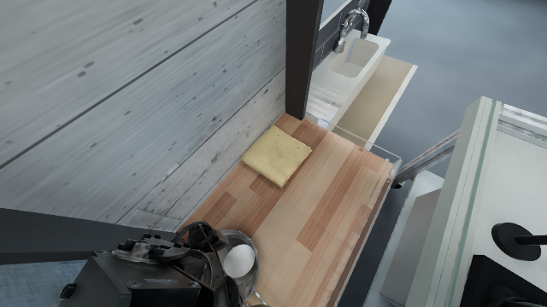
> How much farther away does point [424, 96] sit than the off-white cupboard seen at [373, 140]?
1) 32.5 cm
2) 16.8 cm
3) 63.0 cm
3)
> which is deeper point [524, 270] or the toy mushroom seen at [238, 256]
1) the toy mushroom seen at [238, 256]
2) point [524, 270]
2)
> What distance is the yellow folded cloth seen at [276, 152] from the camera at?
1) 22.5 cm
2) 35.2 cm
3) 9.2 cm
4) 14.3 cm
2)
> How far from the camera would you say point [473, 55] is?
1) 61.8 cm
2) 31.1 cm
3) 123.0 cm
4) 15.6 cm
3)
